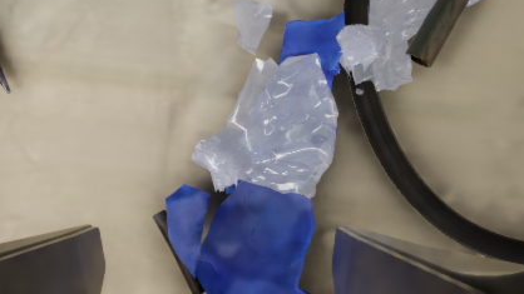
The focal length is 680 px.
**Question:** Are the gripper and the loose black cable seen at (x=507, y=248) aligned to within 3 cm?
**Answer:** no

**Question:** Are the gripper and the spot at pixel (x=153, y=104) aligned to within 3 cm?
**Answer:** yes

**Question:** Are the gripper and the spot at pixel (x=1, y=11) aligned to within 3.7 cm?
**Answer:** no

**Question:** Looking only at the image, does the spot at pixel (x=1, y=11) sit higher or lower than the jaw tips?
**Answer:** higher

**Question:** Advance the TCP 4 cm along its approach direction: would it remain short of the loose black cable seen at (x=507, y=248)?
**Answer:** no

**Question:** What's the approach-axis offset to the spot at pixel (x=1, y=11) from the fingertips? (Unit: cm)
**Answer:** 5.3 cm

